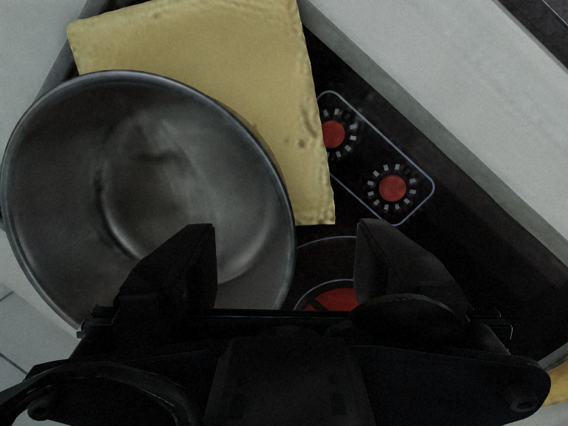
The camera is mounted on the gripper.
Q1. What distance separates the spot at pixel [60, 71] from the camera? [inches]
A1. 7.8

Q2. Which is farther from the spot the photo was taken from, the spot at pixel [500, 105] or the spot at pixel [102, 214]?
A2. spot at pixel [102, 214]

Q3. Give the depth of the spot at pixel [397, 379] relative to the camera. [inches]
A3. 3.3

